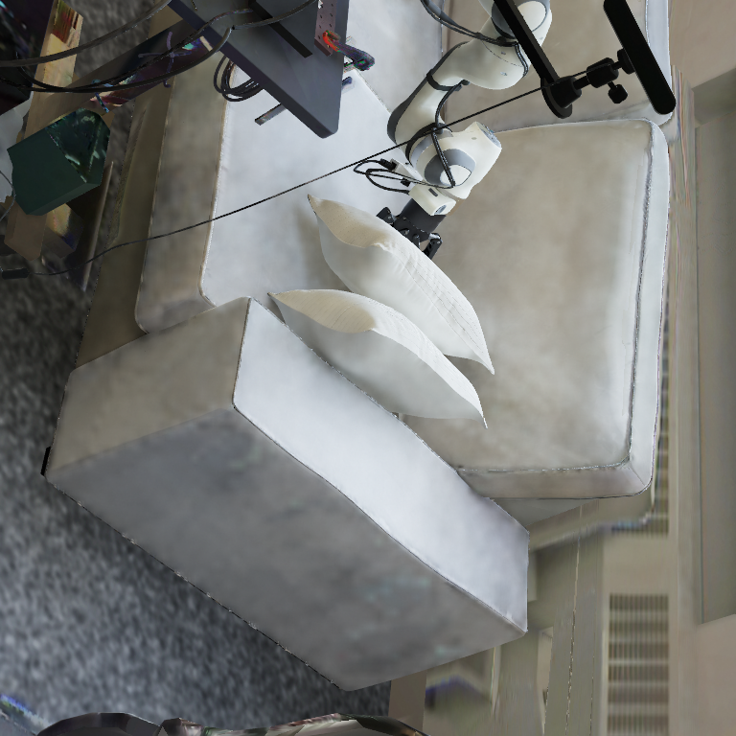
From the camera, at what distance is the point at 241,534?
3.72 metres

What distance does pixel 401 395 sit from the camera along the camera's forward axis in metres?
3.75

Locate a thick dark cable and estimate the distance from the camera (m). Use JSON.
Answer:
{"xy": [95, 42], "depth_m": 3.265}

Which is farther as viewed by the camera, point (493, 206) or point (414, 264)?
point (493, 206)

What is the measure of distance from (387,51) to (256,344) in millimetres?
1157

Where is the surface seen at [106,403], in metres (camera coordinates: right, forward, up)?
(-0.465, 3.655, -0.064)

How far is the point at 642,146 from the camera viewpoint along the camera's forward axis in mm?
4319

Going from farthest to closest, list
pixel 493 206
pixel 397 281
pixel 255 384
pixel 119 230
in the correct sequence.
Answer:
pixel 493 206
pixel 119 230
pixel 397 281
pixel 255 384

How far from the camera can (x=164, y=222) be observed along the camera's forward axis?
377.2cm

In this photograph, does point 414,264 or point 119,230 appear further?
point 119,230

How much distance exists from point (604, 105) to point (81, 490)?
1.50m

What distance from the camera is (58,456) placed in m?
3.66

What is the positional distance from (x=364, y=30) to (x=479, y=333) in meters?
0.83

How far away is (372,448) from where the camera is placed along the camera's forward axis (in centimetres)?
370.5

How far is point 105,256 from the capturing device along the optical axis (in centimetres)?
396.8

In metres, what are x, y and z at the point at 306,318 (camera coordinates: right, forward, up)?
(-0.110, 3.666, 0.088)

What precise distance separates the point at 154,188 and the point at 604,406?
0.95m

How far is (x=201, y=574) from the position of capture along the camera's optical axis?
151.47 inches
